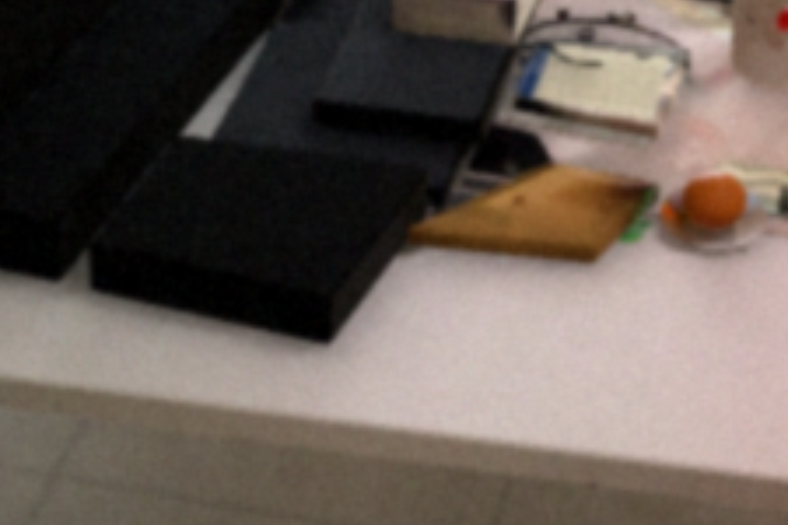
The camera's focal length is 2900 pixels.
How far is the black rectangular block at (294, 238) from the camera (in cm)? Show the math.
True size ≈ 15.6 cm
Edges: (122, 200), (392, 260)
Apparent size = sqrt((392 - 122)^2 + (260 - 200)^2) = 277 px
Depth = focal length * true size / apparent size = 2900 * 15.6 / 277 = 163.3 cm
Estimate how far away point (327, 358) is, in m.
1.574
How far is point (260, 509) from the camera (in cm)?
259.5
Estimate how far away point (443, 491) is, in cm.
262.0
